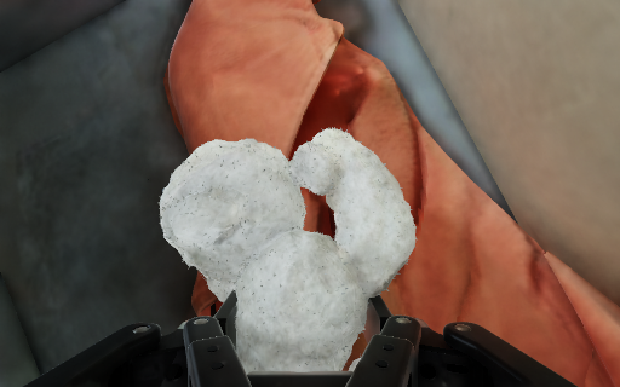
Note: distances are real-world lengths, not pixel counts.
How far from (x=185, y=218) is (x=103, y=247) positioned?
0.211m

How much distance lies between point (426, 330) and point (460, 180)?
136 mm

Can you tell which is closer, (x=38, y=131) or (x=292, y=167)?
(x=292, y=167)

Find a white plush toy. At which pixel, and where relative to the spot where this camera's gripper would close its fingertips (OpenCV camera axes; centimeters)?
(268, 249), offset (-1.3, -3.5, -3.9)

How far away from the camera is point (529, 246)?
0.671 ft

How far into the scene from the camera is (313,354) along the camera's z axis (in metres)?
0.122

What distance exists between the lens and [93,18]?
0.288 m

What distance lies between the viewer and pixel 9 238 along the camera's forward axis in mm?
289

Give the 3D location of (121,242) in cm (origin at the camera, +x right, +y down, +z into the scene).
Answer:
(-15.7, 4.1, 27.7)

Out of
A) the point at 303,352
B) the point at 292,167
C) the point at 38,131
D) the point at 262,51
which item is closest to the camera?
the point at 303,352

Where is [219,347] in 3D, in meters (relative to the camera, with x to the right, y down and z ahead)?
(-0.025, 0.042, 0.091)

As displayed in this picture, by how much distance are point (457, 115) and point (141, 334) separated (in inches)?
9.50

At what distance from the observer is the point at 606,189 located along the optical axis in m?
0.147

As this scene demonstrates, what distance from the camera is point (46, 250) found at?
0.285m

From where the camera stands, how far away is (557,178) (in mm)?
175

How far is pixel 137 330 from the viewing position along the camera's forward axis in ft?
0.359

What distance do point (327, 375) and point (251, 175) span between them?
7.4 cm

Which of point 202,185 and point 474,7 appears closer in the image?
point 202,185
